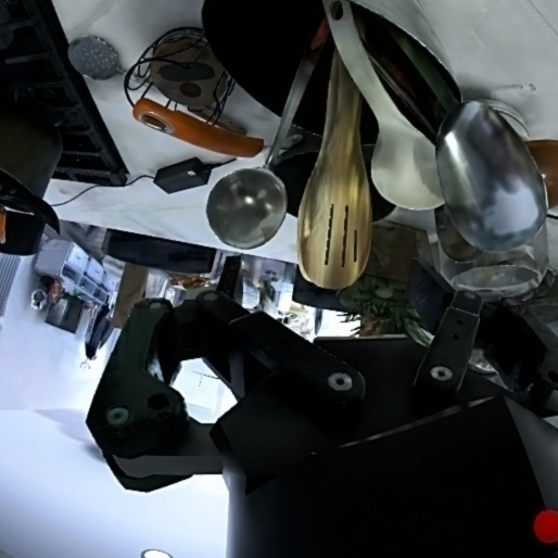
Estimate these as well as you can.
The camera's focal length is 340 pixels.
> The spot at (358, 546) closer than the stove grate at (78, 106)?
yep
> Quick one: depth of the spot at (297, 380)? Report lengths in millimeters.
76 mm
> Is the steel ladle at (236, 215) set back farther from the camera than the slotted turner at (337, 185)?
yep
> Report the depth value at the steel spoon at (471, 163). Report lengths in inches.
7.5 in
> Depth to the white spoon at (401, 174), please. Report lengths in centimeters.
27.6 cm
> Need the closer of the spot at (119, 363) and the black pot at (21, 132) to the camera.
the spot at (119, 363)
